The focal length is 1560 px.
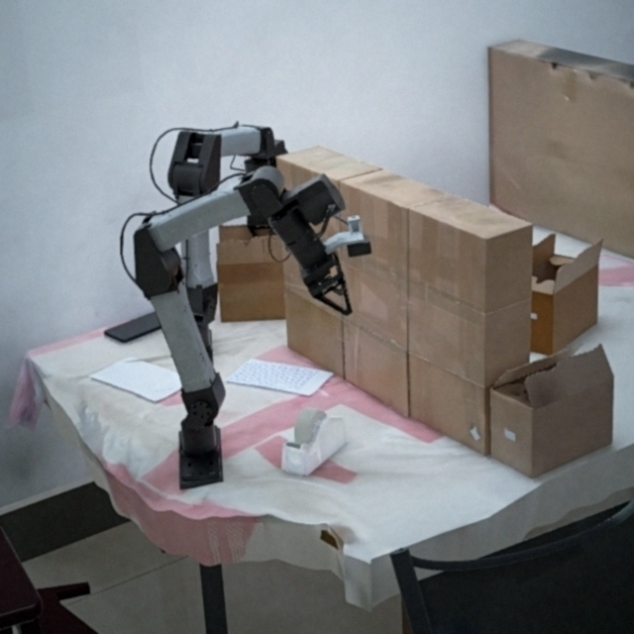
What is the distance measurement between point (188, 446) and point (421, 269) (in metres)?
0.534

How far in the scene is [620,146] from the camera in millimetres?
3614

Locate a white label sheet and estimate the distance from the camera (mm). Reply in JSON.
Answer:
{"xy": [272, 372], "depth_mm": 3209}

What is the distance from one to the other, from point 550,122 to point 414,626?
75.88 inches

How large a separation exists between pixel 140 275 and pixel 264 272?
0.723m

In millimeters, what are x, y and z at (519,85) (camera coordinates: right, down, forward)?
(497, -567, 3835)

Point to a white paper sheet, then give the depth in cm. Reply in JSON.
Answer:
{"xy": [135, 381], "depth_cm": 320.4}

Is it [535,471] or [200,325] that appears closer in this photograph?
[535,471]

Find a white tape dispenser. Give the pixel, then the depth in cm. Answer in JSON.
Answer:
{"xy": [322, 429], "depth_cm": 284.0}

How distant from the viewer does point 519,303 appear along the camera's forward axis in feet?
9.071

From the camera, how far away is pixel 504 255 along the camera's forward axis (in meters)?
2.706

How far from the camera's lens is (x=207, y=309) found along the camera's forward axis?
3260 millimetres

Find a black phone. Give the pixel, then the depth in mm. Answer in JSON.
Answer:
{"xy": [137, 325], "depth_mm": 3458}

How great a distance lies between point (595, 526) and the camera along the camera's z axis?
2255mm

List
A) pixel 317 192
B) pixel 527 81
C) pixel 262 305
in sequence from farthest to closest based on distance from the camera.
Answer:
pixel 527 81
pixel 262 305
pixel 317 192

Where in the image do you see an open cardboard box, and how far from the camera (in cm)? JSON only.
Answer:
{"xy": [560, 421], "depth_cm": 275.2}

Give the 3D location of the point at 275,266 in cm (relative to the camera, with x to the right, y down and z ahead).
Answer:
(-9.0, -10.9, 341.4)

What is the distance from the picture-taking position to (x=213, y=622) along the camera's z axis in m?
3.022

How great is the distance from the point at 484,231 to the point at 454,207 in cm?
13.5

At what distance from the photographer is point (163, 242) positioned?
8.873ft

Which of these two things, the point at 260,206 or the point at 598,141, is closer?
the point at 260,206

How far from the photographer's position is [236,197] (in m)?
2.653
